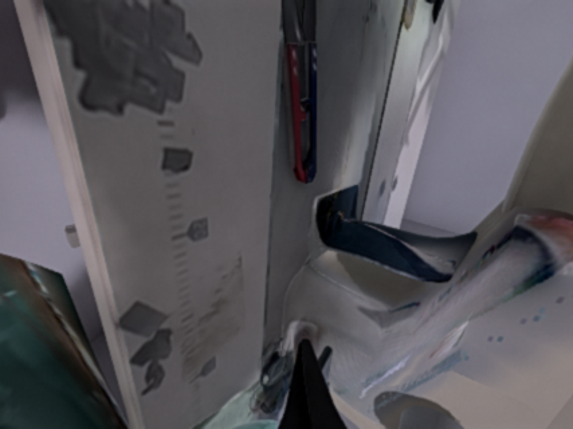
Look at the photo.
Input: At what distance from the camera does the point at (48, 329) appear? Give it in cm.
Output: 16.4 cm or so.
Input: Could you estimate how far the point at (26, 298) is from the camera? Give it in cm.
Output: It's roughly 17.9 cm from the lens.
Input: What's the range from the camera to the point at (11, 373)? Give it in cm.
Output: Close to 15.6 cm.
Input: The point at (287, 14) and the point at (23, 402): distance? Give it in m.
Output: They're about 0.284 m apart.
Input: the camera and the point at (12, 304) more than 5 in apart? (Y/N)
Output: Y
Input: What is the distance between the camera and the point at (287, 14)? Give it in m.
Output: The point at (287, 14) sits about 0.122 m away.
